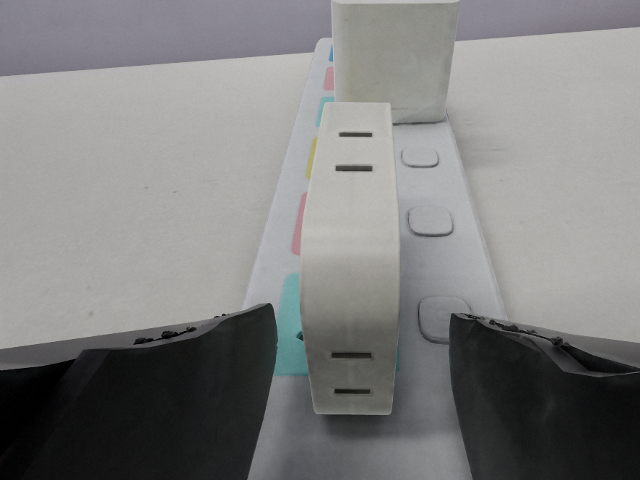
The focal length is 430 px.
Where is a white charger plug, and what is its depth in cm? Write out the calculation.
Location: (373, 27)
Opposite edges: (333, 53), (453, 53)
Apparent size = 453 − 333 = 120 px
Actual size ≈ 5.3 cm
Distance from the camera = focal length × actual size ÷ apparent size = 430 × 5.3 ÷ 120 = 19.0 cm
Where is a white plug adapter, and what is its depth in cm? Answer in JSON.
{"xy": [349, 379], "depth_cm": 8.1}
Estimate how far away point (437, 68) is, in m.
0.195
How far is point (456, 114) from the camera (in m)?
0.285
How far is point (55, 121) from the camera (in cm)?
27.2
